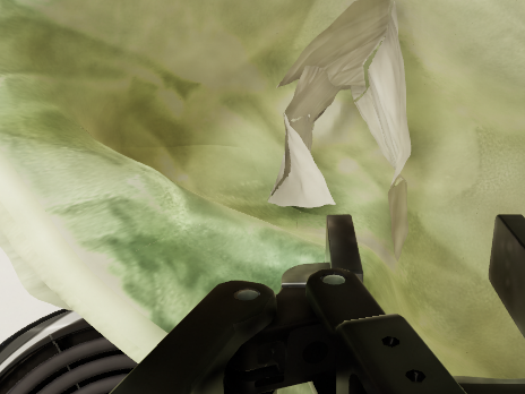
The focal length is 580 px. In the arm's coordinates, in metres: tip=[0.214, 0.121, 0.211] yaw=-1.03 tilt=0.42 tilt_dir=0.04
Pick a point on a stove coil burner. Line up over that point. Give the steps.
Stove coil burner: at (36, 375)
Going straight down, the gripper lands at: (317, 224)
Error right in the image ≈ -0.153 m
Error up in the image ≈ -0.091 m
Image right, in the arm's axes = (cos(yaw), sin(yaw)) = (cos(-1.03), sin(-1.03)) = (0.515, -0.857)
Image up, in the arm's axes = (-sin(yaw), cos(yaw)) = (0.857, 0.515)
Move = error right × image right + error up × image up = -0.153 × (0.515, -0.857) + (-0.091) × (0.857, 0.515) = (-0.157, 0.084) m
Goal = tip + move = (0.214, 0.121) + (-0.157, 0.084) = (0.057, 0.205) m
Length of the move = √((-0.157)² + 0.084²) = 0.178 m
Lined up to begin with (within 0.02 m)? 0.178 ≥ 0.02, so no
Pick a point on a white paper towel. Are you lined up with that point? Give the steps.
White paper towel: at (350, 52)
Going straight down, the gripper lands at: (317, 224)
Error right in the image ≈ 0.008 m
Error up in the image ≈ 0.080 m
Image right, in the arm's axes = (cos(yaw), sin(yaw)) = (cos(-1.03), sin(-1.03)) = (0.515, -0.857)
Image up, in the arm's axes = (-sin(yaw), cos(yaw)) = (0.857, 0.515)
Move = error right × image right + error up × image up = 0.008 × (0.515, -0.857) + 0.080 × (0.857, 0.515) = (0.073, 0.034) m
Goal = tip + move = (0.214, 0.121) + (0.073, 0.034) = (0.287, 0.155) m
Length of the move = √(0.073² + 0.034²) = 0.081 m
Lined up (within 0.02 m)? 0.081 ≥ 0.02, so no
